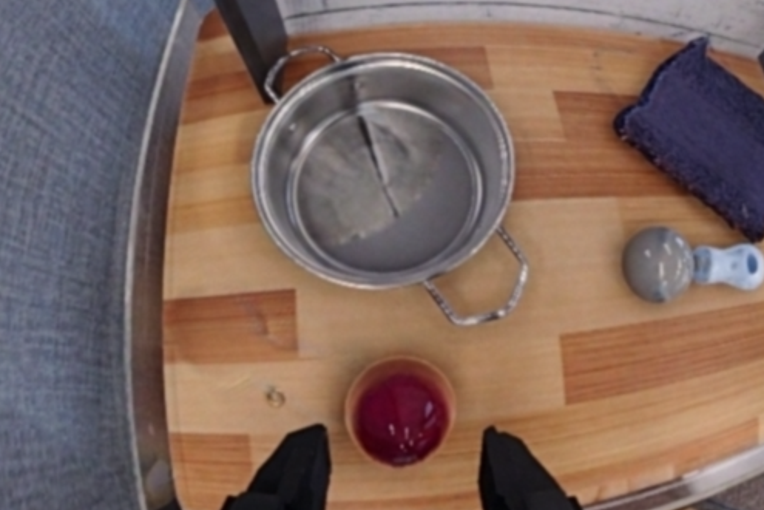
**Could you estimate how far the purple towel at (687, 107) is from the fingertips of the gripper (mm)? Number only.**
216

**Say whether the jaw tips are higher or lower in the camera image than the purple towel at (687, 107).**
lower

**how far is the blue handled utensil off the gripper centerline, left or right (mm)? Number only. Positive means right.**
104

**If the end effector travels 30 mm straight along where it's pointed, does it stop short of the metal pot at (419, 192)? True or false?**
true

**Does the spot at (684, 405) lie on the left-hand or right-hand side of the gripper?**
right

